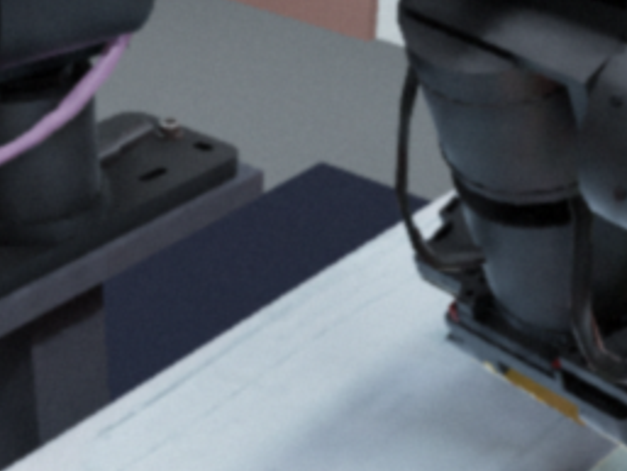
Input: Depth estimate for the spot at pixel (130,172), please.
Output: 66.1 cm
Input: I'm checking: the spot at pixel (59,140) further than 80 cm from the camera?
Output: no
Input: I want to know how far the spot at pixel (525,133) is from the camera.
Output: 37.8 cm
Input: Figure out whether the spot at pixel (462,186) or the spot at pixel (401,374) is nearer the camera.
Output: the spot at pixel (462,186)
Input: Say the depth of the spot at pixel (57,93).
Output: 58.5 cm
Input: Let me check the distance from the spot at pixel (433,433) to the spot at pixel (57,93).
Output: 19.0 cm
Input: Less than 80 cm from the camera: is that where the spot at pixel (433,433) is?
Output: yes
